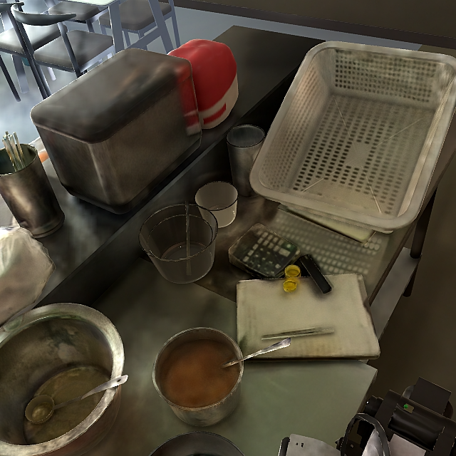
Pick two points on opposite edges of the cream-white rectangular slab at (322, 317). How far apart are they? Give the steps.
True span ≈ 26.6 cm
Edges: (237, 319), (371, 316)
Span in the image = √((371 − 237)² + (319 − 316)²) = 134 px
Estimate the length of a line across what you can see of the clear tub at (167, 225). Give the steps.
True span ≈ 18.3 cm
Edges: (178, 203), (178, 283)
Span in the image = 283 − 203 = 80 px
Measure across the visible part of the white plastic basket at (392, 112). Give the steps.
True span ≈ 38.6 cm
Edges: (282, 101), (438, 155)
Span in the image = √((438 − 282)² + (155 − 101)²) = 165 px
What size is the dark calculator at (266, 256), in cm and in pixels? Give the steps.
True span ≈ 12.7 cm
Edges: (239, 239), (285, 268)
Span in the image = √((285 − 239)² + (268 − 239)²) = 54 px
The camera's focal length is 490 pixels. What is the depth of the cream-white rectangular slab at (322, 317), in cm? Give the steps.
Distance = focal length × true span / span in the image = 490 × 26.6 / 134 = 97.3 cm
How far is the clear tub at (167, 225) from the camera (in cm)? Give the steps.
Distance = focal length × true span / span in the image = 490 × 18.3 / 80 = 112.1 cm
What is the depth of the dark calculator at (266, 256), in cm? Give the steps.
Distance = focal length × true span / span in the image = 490 × 12.7 / 54 = 115.2 cm
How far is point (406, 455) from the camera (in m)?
0.418
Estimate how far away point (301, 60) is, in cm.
151.0
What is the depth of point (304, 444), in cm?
59.1
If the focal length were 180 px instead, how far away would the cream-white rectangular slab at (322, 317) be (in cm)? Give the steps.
Distance = focal length × true span / span in the image = 180 × 26.6 / 134 = 35.7 cm
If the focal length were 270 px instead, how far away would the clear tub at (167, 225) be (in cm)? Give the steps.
Distance = focal length × true span / span in the image = 270 × 18.3 / 80 = 61.8 cm
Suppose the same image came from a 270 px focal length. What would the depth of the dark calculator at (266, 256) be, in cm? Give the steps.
Distance = focal length × true span / span in the image = 270 × 12.7 / 54 = 63.5 cm
